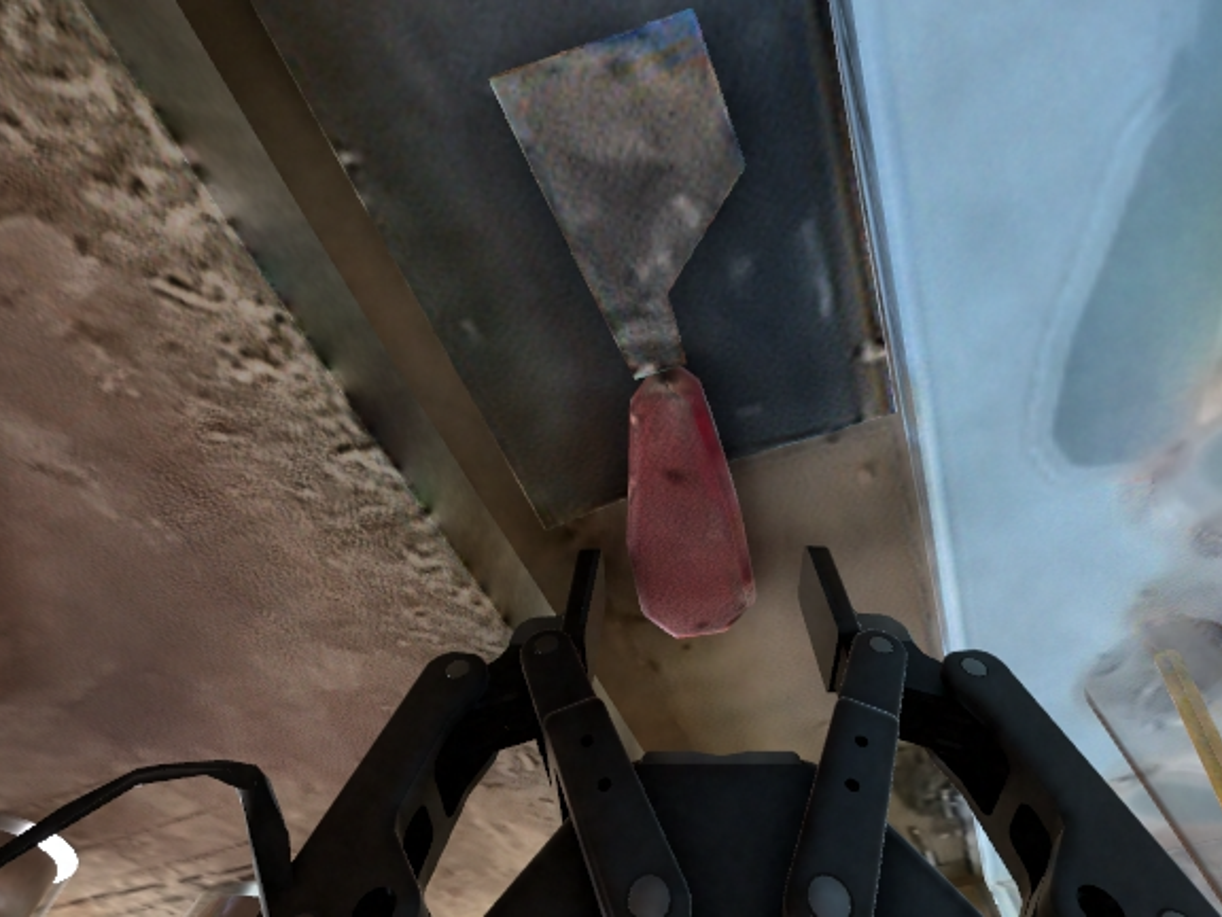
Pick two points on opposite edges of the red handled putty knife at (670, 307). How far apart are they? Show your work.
Physical size ≈ 14.0 cm
Edge pixels: (594, 40), (754, 602)
Apparent size = sqrt((754 - 594)^2 + (602 - 40)^2) = 584 px
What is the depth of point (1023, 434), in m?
0.147
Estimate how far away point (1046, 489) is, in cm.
15.5
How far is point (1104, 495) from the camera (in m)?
0.157
